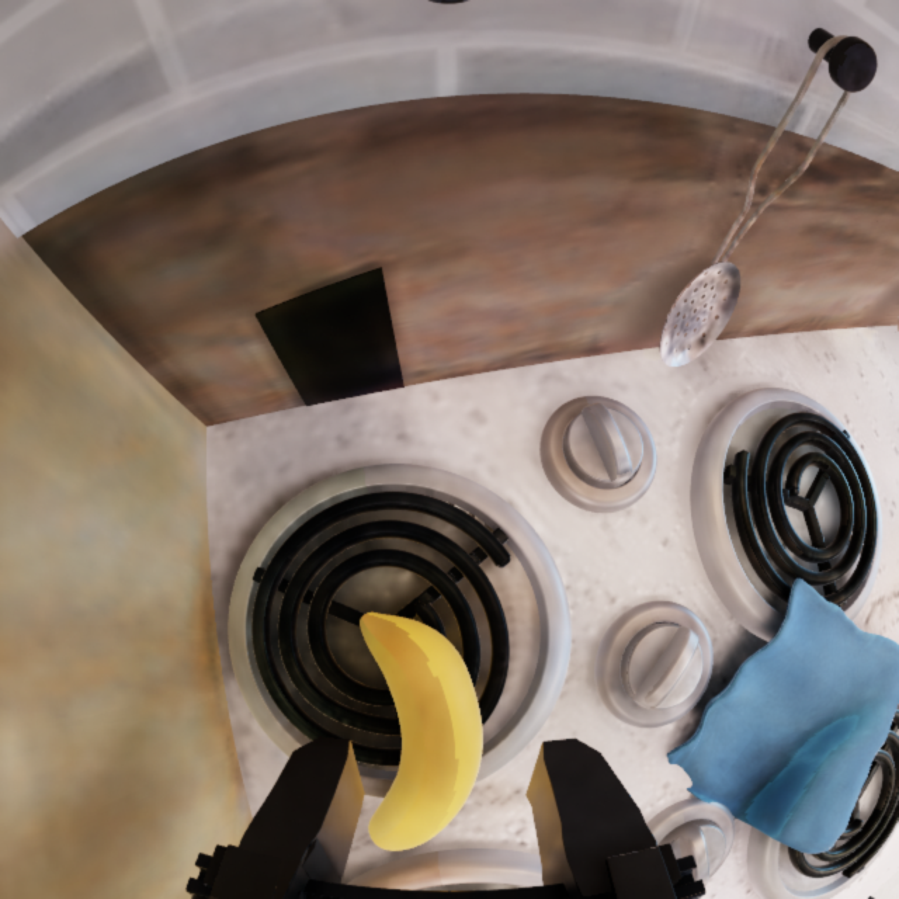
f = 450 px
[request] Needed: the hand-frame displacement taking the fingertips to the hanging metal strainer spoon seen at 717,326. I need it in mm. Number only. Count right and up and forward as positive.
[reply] [+123, +104, +117]
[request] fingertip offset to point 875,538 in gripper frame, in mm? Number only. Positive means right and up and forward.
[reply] [+219, +12, +68]
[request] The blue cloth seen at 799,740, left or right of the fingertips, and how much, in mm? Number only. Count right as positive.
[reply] +158
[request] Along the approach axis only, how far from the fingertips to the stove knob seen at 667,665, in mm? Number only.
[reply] 46
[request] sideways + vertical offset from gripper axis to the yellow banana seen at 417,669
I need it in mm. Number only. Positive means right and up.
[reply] [-8, +4]
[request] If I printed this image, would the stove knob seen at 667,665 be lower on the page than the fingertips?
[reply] no
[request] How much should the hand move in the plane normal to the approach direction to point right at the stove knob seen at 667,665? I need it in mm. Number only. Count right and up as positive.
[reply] [+82, -18]
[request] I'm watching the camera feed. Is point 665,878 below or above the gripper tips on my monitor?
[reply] below
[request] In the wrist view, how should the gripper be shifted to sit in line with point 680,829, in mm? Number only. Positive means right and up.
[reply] [+97, -87]
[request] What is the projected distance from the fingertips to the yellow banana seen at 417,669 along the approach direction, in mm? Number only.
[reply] 30
